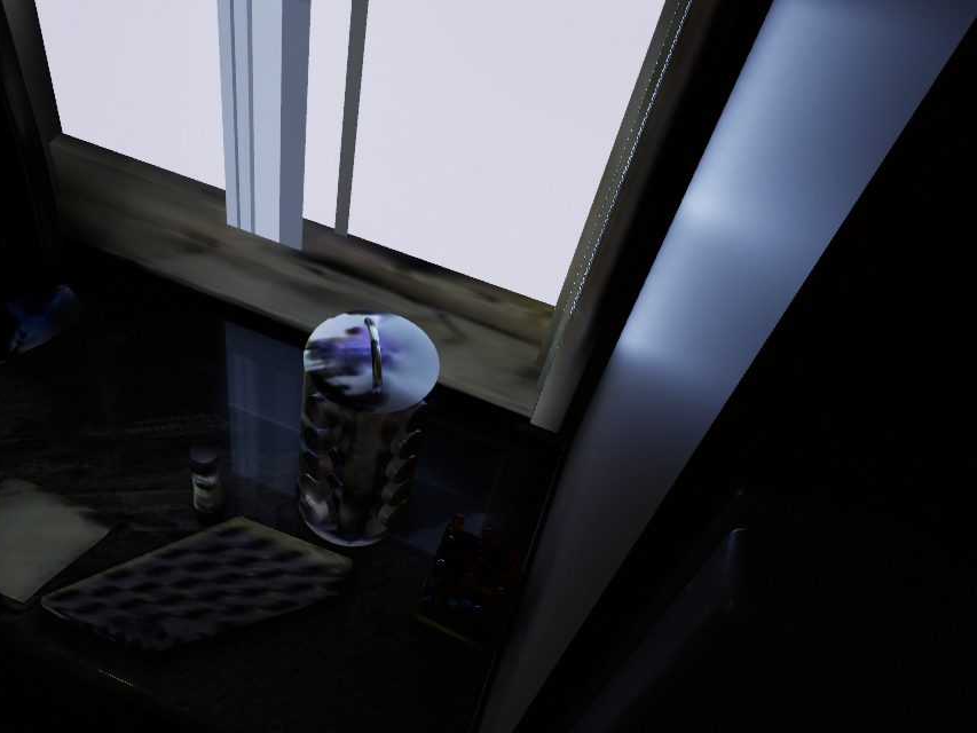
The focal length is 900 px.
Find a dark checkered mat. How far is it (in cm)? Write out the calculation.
Position in the image: (278, 585)
Edges: (78, 625), (323, 548)
Apparent size = sqrt((323 - 78)^2 + (625 - 548)^2) = 257 px
Physical size: about 35.7 cm
Depth = focal length * physical size / apparent size = 900 * 35.7 / 257 = 125.0 cm
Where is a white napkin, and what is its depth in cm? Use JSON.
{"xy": [20, 525], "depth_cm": 135.2}
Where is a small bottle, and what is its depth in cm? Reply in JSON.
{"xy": [210, 458], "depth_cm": 129.8}
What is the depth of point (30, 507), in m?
1.372
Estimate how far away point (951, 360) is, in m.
0.401
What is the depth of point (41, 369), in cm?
154.0
